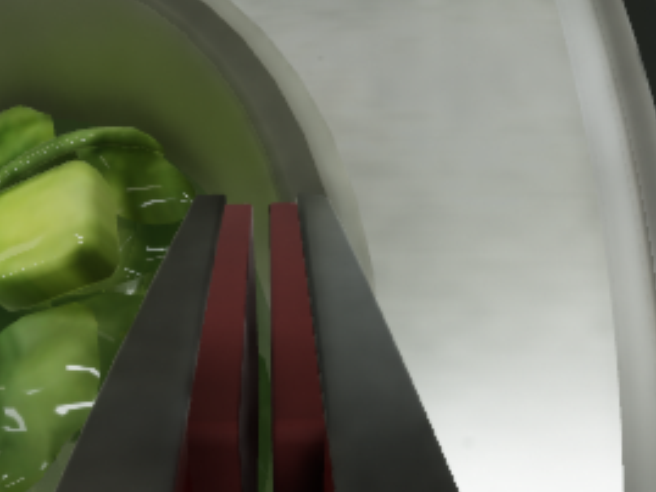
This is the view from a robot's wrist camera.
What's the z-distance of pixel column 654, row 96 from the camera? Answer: Maybe 16.4 centimeters.
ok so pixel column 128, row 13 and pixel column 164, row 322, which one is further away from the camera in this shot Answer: Pixel column 128, row 13.
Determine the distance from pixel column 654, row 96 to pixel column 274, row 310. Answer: Roughly 15.6 centimeters in a straight line.
